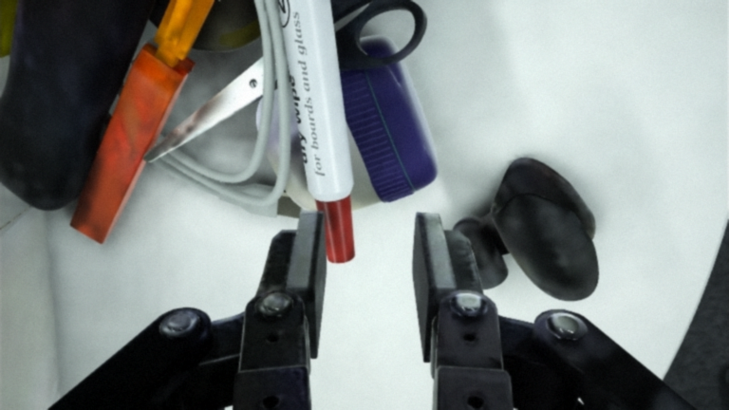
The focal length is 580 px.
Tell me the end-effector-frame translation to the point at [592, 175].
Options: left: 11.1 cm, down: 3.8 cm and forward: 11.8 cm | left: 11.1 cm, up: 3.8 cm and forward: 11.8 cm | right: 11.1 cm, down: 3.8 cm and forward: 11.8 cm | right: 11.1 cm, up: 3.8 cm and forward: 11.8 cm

right: 11.1 cm, down: 3.8 cm and forward: 11.8 cm

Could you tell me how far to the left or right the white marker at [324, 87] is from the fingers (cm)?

left: 1.7 cm

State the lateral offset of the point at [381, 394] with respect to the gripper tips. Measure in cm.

right: 0.9 cm

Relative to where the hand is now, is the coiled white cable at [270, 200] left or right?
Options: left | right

left

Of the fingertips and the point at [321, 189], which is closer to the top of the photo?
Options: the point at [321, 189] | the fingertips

the point at [321, 189]

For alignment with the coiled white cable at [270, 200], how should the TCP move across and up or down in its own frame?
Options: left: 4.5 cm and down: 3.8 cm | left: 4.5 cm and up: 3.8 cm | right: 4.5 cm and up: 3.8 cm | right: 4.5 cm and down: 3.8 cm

left: 4.5 cm and down: 3.8 cm

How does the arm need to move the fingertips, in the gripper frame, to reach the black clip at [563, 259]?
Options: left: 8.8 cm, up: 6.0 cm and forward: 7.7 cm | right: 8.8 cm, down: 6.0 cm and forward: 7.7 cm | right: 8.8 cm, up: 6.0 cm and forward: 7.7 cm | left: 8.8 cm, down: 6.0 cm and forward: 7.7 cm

right: 8.8 cm, down: 6.0 cm and forward: 7.7 cm

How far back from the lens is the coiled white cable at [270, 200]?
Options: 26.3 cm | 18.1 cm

26.3 cm

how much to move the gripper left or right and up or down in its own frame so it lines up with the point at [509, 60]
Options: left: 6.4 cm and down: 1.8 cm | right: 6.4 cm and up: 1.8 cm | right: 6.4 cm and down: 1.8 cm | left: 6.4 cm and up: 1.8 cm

right: 6.4 cm and up: 1.8 cm

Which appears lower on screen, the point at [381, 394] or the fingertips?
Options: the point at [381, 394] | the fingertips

the point at [381, 394]

